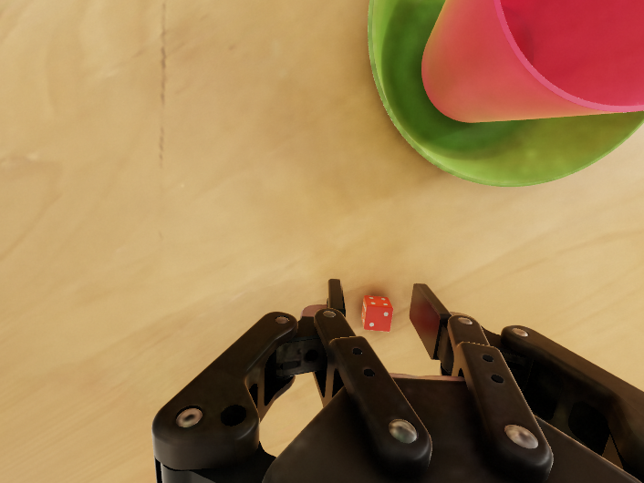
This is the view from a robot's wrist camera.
What's the depth to the red die located at (374,307)?
About 17 centimeters.

What is the direct line distance between the spot at (273,348) and the red die located at (374,307)?
I get 8 centimeters.

How far is the spot at (36,378) away from the spot at (319,62)?
27 centimeters

What depth would a depth sensor at the camera report for the spot at (140,239)?
Roughly 18 centimeters from the viewpoint.

How far is the spot at (147,346) from me, looking through this camera?
Approximately 20 centimeters.

How far apart, point to point, are the spot at (140,239) and the spot at (147,346)?
~7 centimeters

Is the gap between the camera and the spot at (273,348) smaller than 5 centimeters? Return a boolean.
False

Of the two, the spot at (36,378) and the spot at (319,62), which one is farther back?
The spot at (36,378) is further.

